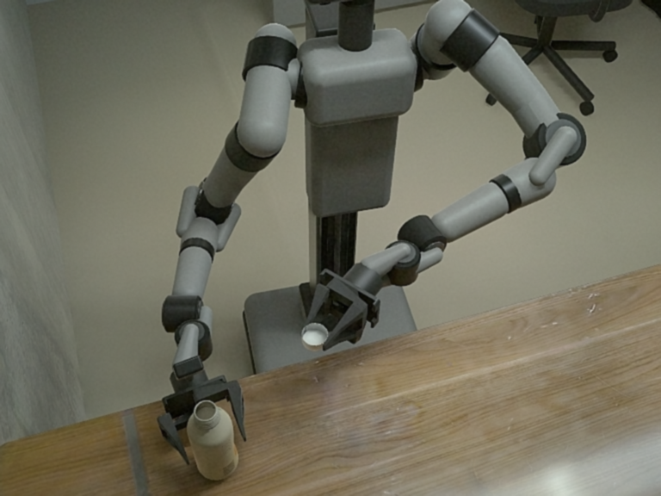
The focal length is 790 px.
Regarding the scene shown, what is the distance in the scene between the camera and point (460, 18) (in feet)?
4.152

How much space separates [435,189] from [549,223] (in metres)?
0.412

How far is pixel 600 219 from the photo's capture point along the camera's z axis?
2.744 m

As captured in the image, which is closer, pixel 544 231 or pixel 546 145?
pixel 546 145

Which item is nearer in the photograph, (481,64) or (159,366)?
(481,64)

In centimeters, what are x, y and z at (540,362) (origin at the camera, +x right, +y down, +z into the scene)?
(37.2, 20.1, 138.9)

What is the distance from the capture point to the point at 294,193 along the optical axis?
280.2cm

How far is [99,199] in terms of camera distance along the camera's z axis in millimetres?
2773

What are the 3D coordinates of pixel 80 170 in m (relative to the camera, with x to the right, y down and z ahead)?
(-0.908, -0.280, 2.857)

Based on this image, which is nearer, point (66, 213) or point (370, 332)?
point (370, 332)

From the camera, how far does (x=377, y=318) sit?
1.196 meters

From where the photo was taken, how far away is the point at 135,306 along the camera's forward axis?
8.190ft

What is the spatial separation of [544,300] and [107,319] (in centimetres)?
148.8

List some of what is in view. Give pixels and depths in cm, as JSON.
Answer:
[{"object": "silver bottle cap", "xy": [315, 334], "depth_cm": 116.7}]

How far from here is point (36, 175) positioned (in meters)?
2.489

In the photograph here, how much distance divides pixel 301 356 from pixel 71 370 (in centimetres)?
65.1

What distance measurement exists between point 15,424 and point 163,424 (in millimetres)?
452

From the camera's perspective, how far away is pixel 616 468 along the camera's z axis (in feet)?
4.164
